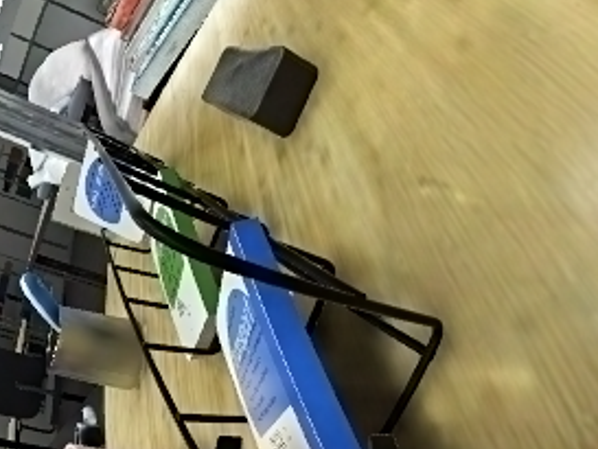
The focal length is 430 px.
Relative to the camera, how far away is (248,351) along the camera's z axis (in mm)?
166

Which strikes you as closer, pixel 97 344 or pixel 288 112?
pixel 288 112

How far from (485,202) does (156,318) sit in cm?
32.0

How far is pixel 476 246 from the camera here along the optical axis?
145 mm

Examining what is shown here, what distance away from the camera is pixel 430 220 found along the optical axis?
6.51 inches

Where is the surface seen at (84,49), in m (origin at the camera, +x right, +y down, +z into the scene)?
(-0.541, -0.417, 0.916)

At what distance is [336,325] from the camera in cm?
19.4

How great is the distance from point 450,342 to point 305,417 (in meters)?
0.059

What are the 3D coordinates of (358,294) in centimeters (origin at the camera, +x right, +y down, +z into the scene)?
(1.6, 1.9, 11.7)

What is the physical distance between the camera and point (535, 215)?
128 millimetres

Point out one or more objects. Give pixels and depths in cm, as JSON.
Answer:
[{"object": "black wire holder", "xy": [312, 272], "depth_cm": 13.5}, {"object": "silver metal pitcher", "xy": [95, 340], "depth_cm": 35.8}]

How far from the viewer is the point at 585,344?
105 millimetres

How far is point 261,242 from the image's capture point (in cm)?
15.3

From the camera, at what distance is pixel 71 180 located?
0.570m

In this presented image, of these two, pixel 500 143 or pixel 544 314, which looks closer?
pixel 544 314

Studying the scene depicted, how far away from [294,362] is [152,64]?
0.679m

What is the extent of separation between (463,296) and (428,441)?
0.055 m

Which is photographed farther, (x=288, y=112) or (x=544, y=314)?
(x=288, y=112)
